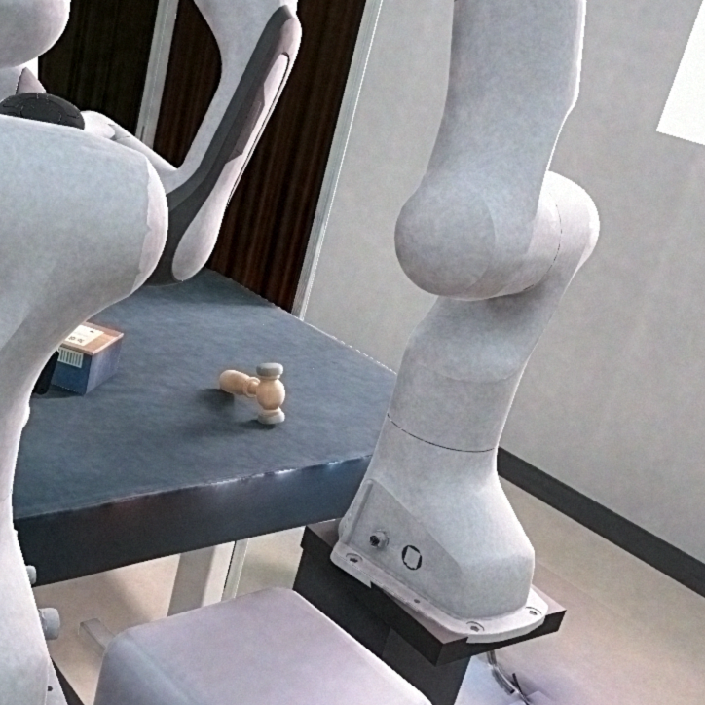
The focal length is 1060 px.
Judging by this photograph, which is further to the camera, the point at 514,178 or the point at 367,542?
the point at 367,542

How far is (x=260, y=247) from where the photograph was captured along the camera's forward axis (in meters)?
1.925

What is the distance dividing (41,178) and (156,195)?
0.239ft

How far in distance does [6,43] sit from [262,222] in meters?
1.293

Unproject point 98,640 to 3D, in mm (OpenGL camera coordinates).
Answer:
(-481, -547, -1954)

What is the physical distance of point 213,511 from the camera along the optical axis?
1.161 meters

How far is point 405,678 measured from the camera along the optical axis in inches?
40.92

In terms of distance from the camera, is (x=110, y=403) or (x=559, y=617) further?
(x=110, y=403)

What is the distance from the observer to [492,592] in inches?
37.78

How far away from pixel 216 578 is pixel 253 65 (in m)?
1.054

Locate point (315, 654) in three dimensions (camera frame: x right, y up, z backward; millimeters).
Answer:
(-29, -243, -839)

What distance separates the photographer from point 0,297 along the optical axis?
61.5cm

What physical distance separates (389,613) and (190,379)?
543 mm

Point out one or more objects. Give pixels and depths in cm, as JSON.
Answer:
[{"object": "wooden mallet", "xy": [272, 393], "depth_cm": 130.4}]

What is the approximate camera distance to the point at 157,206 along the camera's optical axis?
2.115ft

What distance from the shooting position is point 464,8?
2.981 ft

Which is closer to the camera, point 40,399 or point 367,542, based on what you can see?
point 367,542

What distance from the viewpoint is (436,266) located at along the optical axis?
86.7 centimetres
